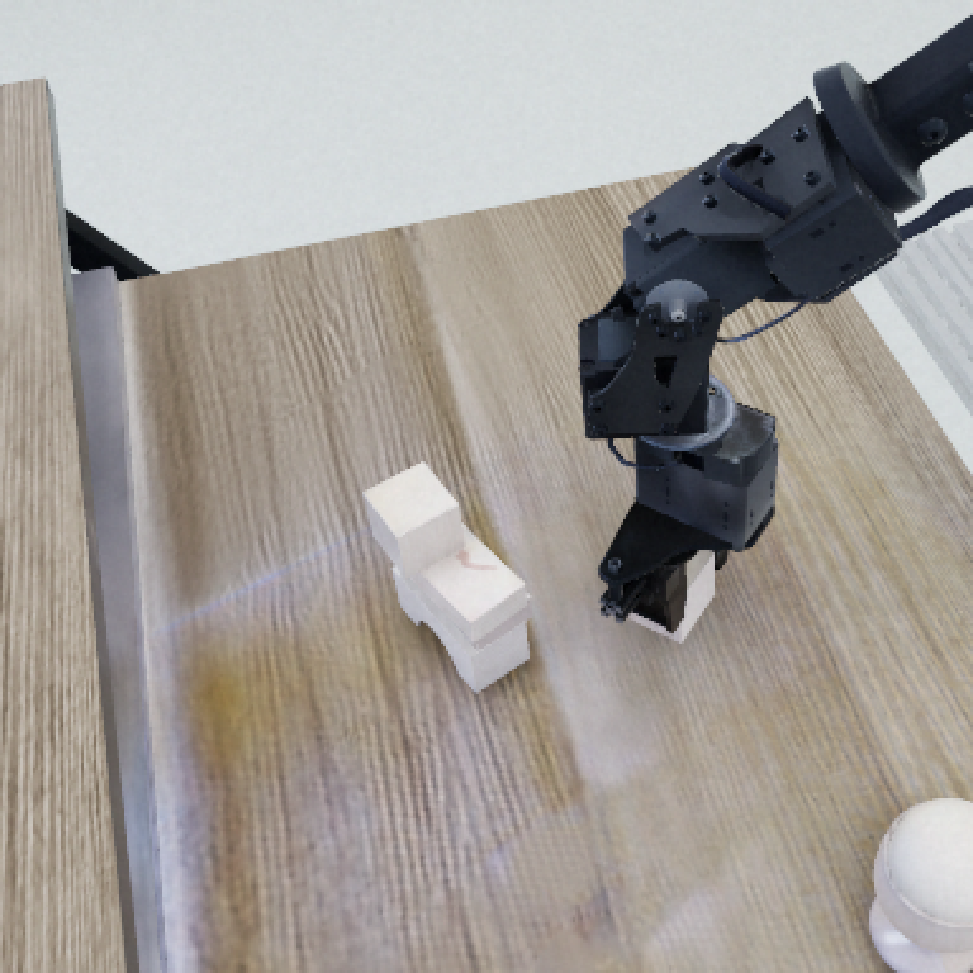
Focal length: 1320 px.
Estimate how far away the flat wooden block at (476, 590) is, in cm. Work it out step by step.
Real size ≈ 3.7 cm
Opposite edges: (443, 557), (506, 620)
Size in pixels = √((506 − 443)² + (620 − 557)²) = 89 px
Distance = focal length × real size ÷ size in pixels = 1320 × 3.7 ÷ 89 = 54.9 cm
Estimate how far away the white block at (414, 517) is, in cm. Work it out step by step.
Real size ≈ 3.9 cm
Opposite edges: (392, 478), (438, 560)
Size in pixels = √((438 − 392)² + (560 − 478)²) = 94 px
Distance = focal length × real size ÷ size in pixels = 1320 × 3.9 ÷ 94 = 54.8 cm
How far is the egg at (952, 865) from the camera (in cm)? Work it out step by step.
Real size ≈ 4.0 cm
Opposite edges: (952, 798), (952, 921)
Size in pixels = 921 − 798 = 123 px
Distance = focal length × real size ÷ size in pixels = 1320 × 4.0 ÷ 123 = 42.9 cm
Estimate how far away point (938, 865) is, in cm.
44.1
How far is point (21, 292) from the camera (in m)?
0.561
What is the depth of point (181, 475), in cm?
67.2
